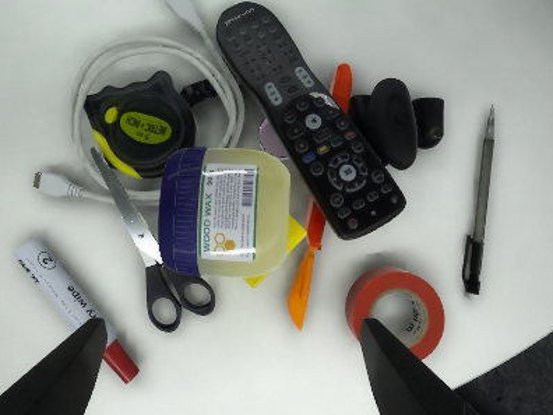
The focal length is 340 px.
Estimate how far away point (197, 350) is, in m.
0.258
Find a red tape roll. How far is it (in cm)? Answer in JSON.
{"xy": [423, 306], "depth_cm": 24.2}
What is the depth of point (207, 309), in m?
0.254
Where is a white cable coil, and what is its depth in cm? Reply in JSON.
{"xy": [178, 2], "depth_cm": 25.3}
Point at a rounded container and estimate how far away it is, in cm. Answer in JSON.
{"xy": [240, 217], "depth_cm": 16.9}
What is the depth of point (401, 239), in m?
0.264
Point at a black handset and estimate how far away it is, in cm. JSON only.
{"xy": [328, 154], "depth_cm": 21.9}
